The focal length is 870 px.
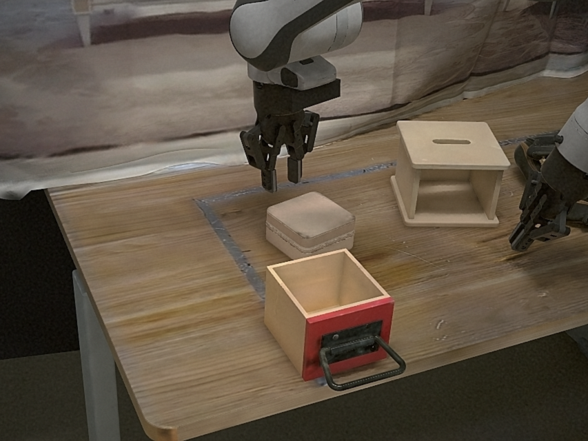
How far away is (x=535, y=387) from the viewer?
233.7 centimetres

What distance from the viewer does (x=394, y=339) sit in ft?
3.653

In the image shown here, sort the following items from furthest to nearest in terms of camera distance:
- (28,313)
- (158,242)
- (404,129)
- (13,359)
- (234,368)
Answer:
(13,359), (28,313), (404,129), (158,242), (234,368)

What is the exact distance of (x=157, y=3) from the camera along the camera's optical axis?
137.8cm

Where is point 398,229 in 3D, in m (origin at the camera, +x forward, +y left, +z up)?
(1.341, -0.162, -0.013)

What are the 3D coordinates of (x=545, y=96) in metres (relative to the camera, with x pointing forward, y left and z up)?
(1.815, -0.524, 0.258)

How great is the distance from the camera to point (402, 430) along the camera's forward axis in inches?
85.67

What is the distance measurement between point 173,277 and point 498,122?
2.612ft

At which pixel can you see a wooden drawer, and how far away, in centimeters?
(320, 341), 101.2 centimeters

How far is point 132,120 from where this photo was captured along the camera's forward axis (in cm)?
141.6

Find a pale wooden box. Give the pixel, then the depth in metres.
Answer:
(470, 166), 1.296 metres

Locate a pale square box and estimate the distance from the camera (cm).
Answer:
(318, 225), 123.9 cm

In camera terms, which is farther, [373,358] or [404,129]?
[404,129]

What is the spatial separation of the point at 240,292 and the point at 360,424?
1.114 metres

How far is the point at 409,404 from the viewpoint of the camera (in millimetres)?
2257

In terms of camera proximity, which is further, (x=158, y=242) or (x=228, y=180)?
(x=228, y=180)

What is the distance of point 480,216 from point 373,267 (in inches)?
8.90

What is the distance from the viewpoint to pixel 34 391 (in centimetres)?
222.3

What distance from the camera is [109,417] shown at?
1.382 metres

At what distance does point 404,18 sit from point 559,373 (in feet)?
4.177
